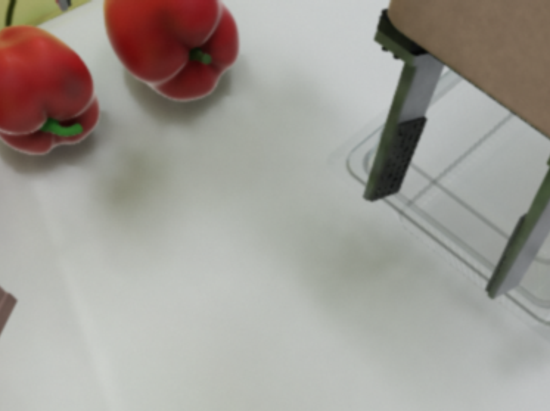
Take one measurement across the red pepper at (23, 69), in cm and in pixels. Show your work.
True span ≈ 7.9 cm
Edges: (8, 26), (51, 150)
Span in pixels = sqrt((51 - 8)^2 + (150 - 26)^2) = 131 px
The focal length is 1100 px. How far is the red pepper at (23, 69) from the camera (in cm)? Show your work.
Distance = focal length * true span / span in pixels = 1100 * 7.9 / 131 = 66.3 cm
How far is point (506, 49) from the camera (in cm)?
50.6
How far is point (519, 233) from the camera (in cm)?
54.8
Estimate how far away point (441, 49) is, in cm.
52.8
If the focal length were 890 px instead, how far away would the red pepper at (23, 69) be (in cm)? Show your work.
Distance = focal length * true span / span in pixels = 890 * 7.9 / 131 = 53.7 cm
